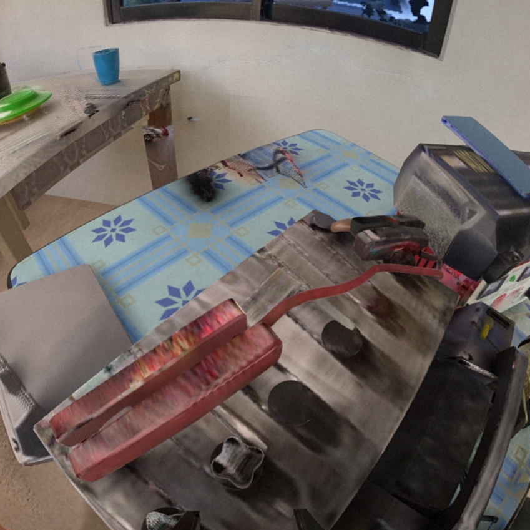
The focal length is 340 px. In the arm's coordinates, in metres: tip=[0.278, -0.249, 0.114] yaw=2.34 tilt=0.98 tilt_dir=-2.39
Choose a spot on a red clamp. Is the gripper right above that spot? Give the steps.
Red clamp: at (177, 365)
Spot straight below the gripper: (247, 514)
Gap right in the picture ~ -0.028 m
Gap up in the picture ~ 0.054 m
Picture right, in the arm's axes = (cos(yaw), sin(yaw)) = (cos(2.34), sin(2.34)) = (-0.696, 0.718)
Picture up, in the arm's axes = (-sin(yaw), cos(yaw)) = (-0.718, -0.696)
Move = gap right * picture right + gap up * picture up = -0.028 * (-0.696, 0.718) + 0.054 * (-0.718, -0.696) = (-0.019, -0.058) m
New position = tip + move = (0.278, -0.249) + (-0.019, -0.058) = (0.259, -0.307) m
Length of the move = sqrt((-0.019)**2 + (-0.058)**2) = 0.061 m
Lined up (within 0.02 m)? 0.061 >= 0.02, so no
